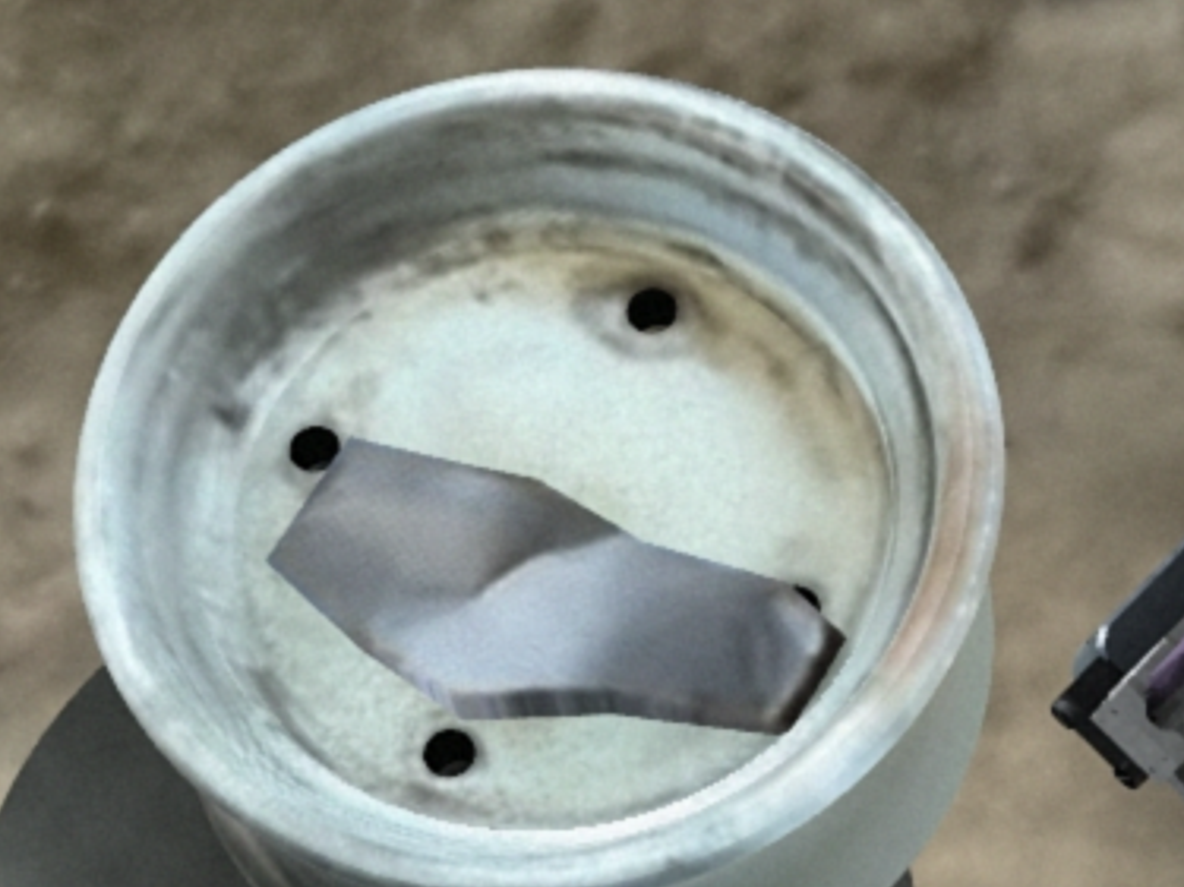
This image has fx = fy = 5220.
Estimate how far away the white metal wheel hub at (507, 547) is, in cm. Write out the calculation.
Actual size ~ 19.9 cm
Endpoints: (75, 547), (994, 547)
Size in the image = 994 - 75 = 919 px
Depth = focal length * actual size / size in the image = 5220 * 19.9 / 919 = 113.0 cm
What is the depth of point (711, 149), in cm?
116.9
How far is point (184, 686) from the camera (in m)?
1.122
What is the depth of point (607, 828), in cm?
112.1
